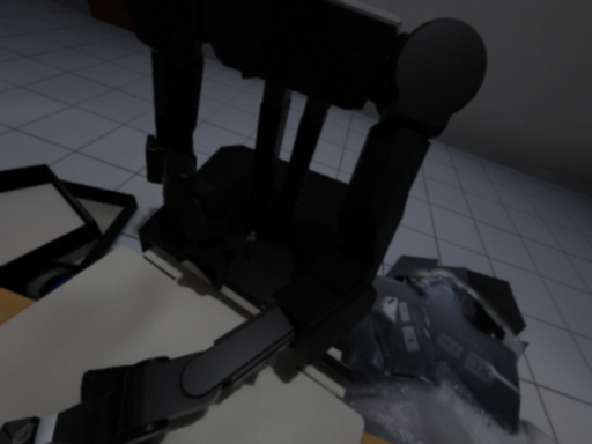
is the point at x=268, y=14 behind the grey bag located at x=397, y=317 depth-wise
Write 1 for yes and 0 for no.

0

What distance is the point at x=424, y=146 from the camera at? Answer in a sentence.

The point at x=424, y=146 appears at a camera distance of 36.6 cm.

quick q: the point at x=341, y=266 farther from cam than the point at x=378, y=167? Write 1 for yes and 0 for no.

1

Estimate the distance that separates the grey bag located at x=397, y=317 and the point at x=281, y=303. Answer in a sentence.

The straight-line distance between the grey bag located at x=397, y=317 and the point at x=281, y=303 is 60.0 cm.

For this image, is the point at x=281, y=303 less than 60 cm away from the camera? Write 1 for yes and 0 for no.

1

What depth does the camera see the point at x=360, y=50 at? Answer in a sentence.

Relative to the camera, the point at x=360, y=50 sits at a depth of 31.7 cm.

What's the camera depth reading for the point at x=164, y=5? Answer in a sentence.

The point at x=164, y=5 sits 33.4 cm from the camera.

